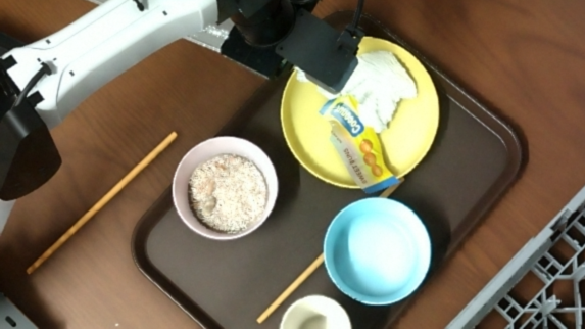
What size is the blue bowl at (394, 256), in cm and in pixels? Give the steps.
True size: about 11.9 cm
Edges: (323, 251), (430, 251)
Size in the image = 430 - 323 = 107 px
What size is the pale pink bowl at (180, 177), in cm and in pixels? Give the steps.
True size: about 12.0 cm
Edges: (172, 188), (277, 188)
Size in the image = 277 - 172 = 105 px
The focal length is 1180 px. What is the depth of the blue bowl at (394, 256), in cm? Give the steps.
Depth = focal length * true size / size in the image = 1180 * 11.9 / 107 = 131.2 cm
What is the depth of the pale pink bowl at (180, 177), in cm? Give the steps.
Depth = focal length * true size / size in the image = 1180 * 12.0 / 105 = 134.9 cm
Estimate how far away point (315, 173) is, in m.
1.37
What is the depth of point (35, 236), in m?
1.39
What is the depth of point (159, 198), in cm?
137.2
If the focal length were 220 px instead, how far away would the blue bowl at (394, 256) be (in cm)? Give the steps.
Depth = focal length * true size / size in the image = 220 * 11.9 / 107 = 24.5 cm
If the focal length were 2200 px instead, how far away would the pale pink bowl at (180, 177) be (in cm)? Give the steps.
Depth = focal length * true size / size in the image = 2200 * 12.0 / 105 = 251.4 cm
